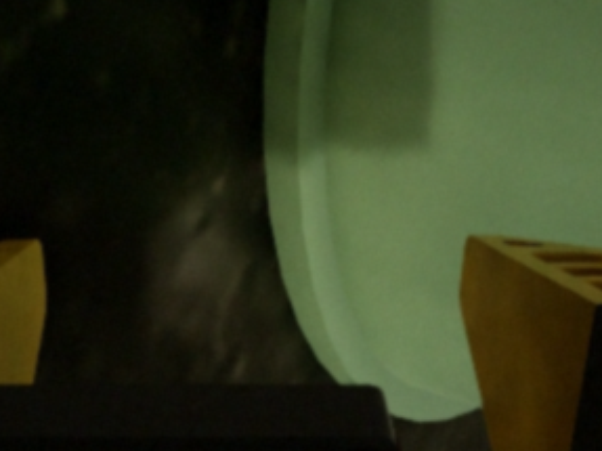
What is the depth value of the spot at pixel (420, 187) in centimetres? Just the number.
26.2
the spot at pixel (431, 7) or the spot at pixel (414, 273) nearer to camera
spot at pixel (431, 7)
I'm trying to figure out if the spot at pixel (389, 292) or the spot at pixel (496, 368) is closer to the camera. Which?
spot at pixel (496, 368)
